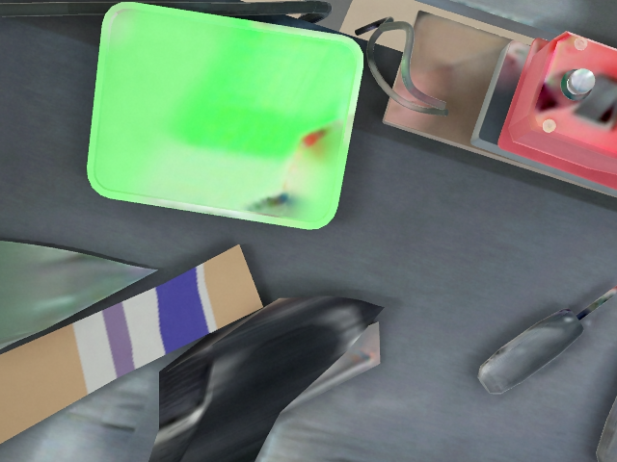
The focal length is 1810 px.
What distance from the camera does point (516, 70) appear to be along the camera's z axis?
32.02 inches

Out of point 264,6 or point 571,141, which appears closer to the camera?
point 571,141

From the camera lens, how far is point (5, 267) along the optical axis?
0.824 metres

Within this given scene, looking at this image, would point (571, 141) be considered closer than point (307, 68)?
Yes

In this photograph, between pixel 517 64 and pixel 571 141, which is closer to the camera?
pixel 571 141

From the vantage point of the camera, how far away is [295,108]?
81.5 cm

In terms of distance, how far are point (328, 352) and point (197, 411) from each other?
0.067m

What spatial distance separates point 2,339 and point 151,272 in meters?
0.074

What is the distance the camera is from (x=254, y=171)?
813mm

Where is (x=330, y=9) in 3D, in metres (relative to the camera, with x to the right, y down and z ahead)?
(0.010, -0.105, 0.854)

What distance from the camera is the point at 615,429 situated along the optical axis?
83.3cm

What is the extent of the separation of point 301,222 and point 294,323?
0.153 ft

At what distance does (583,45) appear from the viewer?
755mm

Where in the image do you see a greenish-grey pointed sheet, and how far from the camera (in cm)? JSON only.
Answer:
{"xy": [11, 296], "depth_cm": 81.9}

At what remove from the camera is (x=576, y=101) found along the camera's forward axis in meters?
0.756

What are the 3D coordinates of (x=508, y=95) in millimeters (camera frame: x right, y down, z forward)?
(90, -61, 813)

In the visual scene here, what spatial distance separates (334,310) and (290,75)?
10.8 centimetres

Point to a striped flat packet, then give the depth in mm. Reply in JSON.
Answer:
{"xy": [114, 339], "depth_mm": 825}

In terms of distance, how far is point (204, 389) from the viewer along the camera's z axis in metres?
0.828
